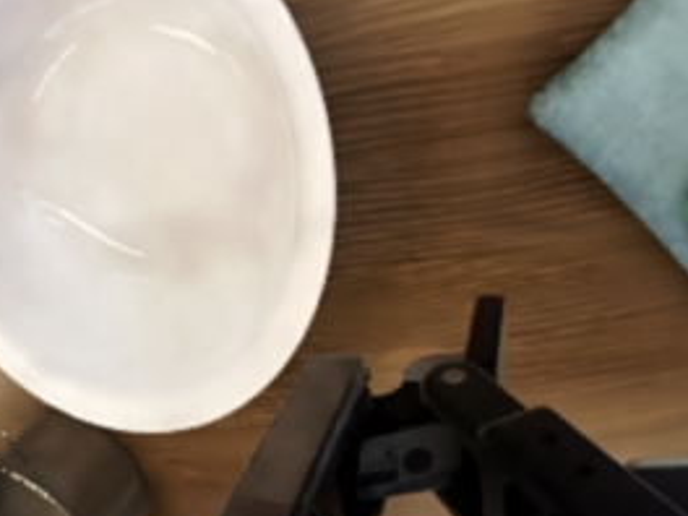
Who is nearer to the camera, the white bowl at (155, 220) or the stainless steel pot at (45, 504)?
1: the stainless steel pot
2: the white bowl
2
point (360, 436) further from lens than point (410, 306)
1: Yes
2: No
2
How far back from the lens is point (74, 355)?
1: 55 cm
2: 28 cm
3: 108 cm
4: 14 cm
2
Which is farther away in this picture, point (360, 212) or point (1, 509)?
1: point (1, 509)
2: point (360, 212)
1
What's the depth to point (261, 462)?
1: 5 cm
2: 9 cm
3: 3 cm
2
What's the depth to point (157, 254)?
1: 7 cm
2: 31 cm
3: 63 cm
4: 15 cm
2
